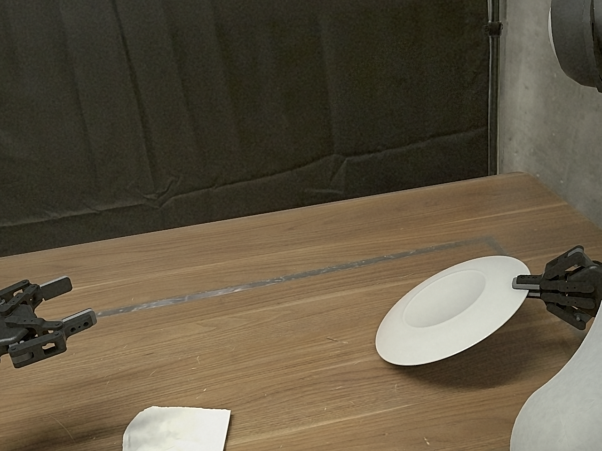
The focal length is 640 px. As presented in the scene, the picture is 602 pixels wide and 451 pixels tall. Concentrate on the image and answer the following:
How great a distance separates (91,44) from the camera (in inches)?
46.47

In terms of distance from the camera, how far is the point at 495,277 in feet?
3.129

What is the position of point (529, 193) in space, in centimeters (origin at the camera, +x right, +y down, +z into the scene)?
(51.2, -7.2, 143.5)

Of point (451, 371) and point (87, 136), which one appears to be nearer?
point (451, 371)

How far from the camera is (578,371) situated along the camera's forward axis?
1.306 feet

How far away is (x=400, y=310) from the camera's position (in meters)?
1.036

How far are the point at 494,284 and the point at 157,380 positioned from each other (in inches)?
20.89

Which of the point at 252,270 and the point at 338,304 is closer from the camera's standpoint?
the point at 338,304

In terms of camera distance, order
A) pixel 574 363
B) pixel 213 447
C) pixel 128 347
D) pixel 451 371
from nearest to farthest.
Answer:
pixel 574 363
pixel 213 447
pixel 451 371
pixel 128 347

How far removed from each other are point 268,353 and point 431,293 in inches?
10.93

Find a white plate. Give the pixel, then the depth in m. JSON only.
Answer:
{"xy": [437, 305], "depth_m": 0.981}

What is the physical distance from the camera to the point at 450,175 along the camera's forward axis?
1.540 metres

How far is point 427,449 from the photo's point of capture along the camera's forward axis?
33.38 inches

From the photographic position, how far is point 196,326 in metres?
1.101

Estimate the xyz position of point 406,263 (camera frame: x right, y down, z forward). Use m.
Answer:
(0.202, 0.072, 1.226)

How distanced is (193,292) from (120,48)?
0.474 meters

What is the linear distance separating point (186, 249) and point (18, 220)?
34.3 cm

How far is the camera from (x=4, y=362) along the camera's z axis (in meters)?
1.051
